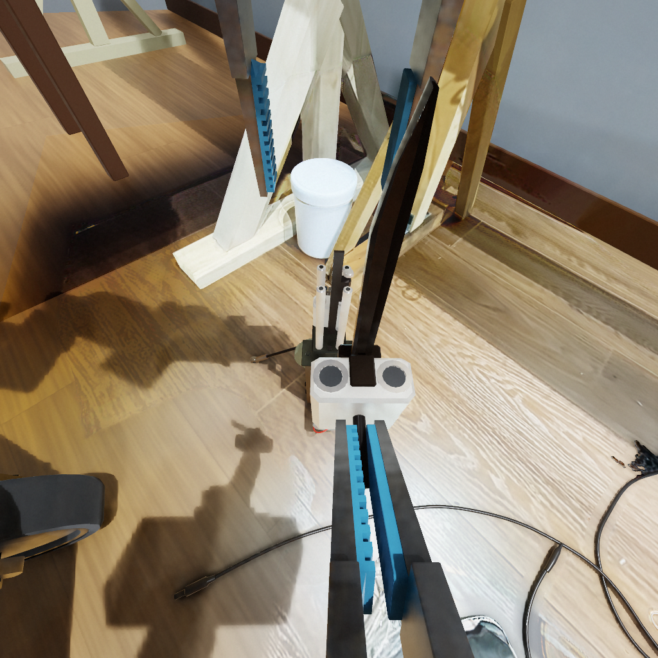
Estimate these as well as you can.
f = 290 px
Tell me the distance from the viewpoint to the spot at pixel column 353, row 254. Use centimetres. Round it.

It's roughly 56 cm from the lens.

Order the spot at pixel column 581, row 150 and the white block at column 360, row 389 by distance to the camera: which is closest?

The white block at column 360, row 389 sits closer.

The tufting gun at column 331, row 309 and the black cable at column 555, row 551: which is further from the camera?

the black cable

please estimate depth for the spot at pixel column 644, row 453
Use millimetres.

It's about 432 mm away.

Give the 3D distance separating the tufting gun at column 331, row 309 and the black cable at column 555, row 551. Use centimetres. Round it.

Around 41 cm, point to point.

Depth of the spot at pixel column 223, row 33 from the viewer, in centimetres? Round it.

I'd say 10 cm.

